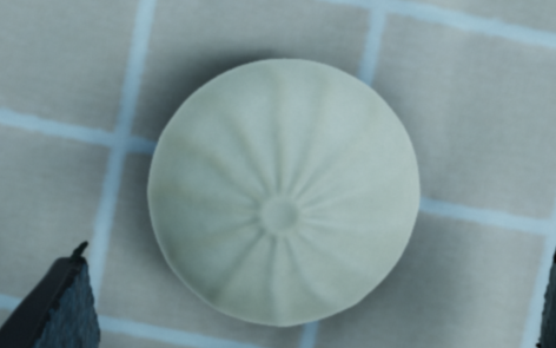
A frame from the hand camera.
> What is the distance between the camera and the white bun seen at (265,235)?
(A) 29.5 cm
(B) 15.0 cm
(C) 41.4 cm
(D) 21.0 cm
B
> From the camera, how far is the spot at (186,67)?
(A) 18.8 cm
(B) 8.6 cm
A
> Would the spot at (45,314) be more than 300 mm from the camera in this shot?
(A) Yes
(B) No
B
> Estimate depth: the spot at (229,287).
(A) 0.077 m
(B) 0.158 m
B
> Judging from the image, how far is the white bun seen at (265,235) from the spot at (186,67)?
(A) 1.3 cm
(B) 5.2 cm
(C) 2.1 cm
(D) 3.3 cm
B
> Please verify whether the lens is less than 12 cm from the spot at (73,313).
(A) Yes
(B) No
B
